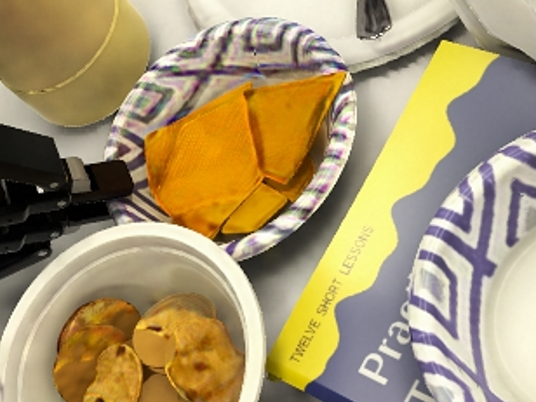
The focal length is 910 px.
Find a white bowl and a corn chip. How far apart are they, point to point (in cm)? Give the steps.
White bowl: pixel (145, 281), depth ≈ 50.5 cm
Corn chip: pixel (254, 214), depth ≈ 49.2 cm
Gap in the image plane ≈ 7.0 cm
Depth gap = 50.5 - 49.2 = 1.3 cm
Distance = √(gap in the image plane² + depth gap²) = √(7.0² + 1.3²) = 7.1 cm
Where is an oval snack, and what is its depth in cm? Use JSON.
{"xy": [119, 388], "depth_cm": 49.2}
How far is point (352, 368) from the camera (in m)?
0.415
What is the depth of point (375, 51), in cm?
49.6
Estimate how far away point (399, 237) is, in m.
0.424
